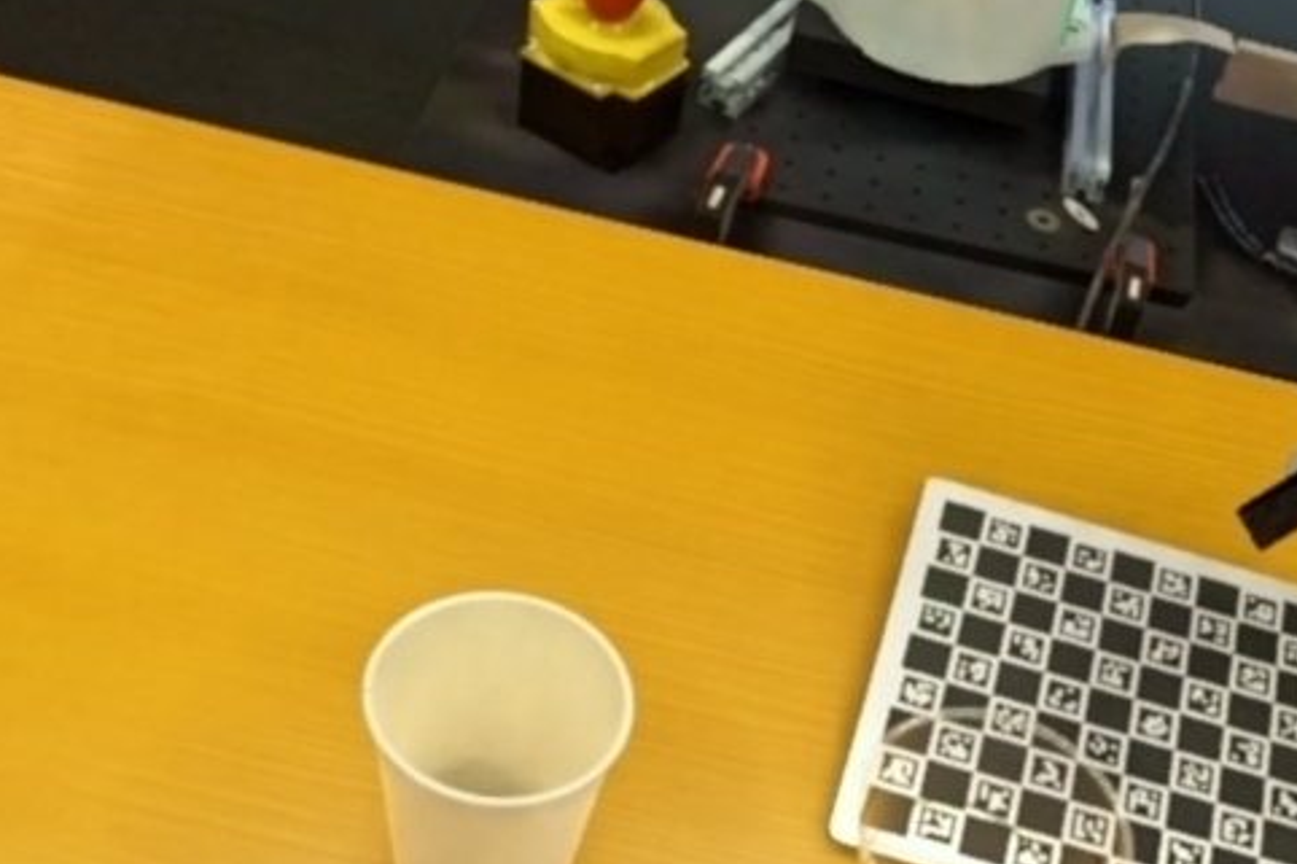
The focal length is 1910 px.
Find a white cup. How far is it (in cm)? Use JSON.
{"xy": [448, 717], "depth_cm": 69.1}
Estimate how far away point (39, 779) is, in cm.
70.1
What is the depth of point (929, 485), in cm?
87.5
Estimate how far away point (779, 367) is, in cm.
94.5
